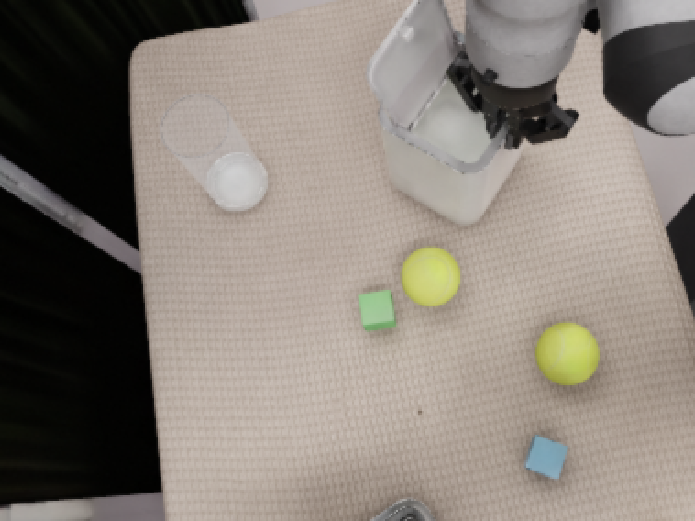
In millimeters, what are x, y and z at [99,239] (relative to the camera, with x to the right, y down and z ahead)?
(-418, -36, 1283)

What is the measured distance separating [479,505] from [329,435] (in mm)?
181

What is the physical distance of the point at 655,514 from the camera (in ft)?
2.370

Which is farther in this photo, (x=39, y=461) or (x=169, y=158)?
(x=39, y=461)

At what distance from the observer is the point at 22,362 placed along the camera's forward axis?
1.022m

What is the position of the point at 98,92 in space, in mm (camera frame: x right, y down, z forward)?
(-371, -255, 1131)

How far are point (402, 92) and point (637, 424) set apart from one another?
436mm

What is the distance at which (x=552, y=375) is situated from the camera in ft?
2.407

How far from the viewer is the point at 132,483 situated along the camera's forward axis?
129.2 cm

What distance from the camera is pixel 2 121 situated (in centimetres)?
99.4

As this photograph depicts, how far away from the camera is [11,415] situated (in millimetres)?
980

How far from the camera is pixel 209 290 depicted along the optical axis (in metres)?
0.871

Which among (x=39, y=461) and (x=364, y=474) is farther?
(x=39, y=461)

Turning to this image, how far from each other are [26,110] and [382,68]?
58.9 cm

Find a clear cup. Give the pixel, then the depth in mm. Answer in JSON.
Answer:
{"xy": [208, 127], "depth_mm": 838}

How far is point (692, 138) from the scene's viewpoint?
1518 millimetres

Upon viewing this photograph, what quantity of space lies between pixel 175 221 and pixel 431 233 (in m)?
0.317
